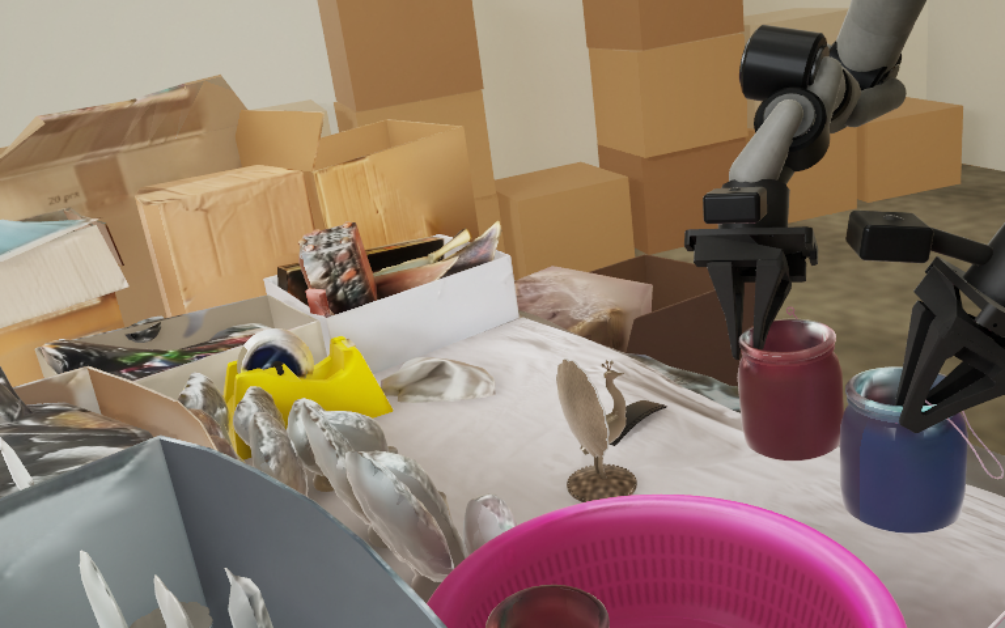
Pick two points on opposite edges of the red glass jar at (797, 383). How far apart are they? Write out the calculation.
Actual size ≈ 8.1 cm
Edges: (738, 386), (842, 381)
Size in pixels = √((842 − 738)² + (386 − 381)²) = 104 px
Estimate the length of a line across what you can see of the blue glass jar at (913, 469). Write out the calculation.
Actual size ≈ 11.1 cm
Edges: (846, 397), (957, 517)
Size in pixels = √((957 − 846)² + (517 − 397)²) = 163 px
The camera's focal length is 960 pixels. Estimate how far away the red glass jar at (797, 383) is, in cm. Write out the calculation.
Distance from the camera = focal length × actual size / size in pixels = 960 × 8.1 / 104 = 74.8 cm
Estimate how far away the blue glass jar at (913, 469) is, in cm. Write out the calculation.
Distance from the camera = focal length × actual size / size in pixels = 960 × 11.1 / 163 = 65.4 cm
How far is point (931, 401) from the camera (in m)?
0.648
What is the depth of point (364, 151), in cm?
182.4
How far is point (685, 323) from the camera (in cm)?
154.6
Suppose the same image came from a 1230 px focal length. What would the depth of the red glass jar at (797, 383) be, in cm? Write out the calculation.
Distance from the camera = focal length × actual size / size in pixels = 1230 × 8.1 / 104 = 95.8 cm
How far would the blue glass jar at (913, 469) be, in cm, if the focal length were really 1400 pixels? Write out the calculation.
Distance from the camera = focal length × actual size / size in pixels = 1400 × 11.1 / 163 = 95.3 cm
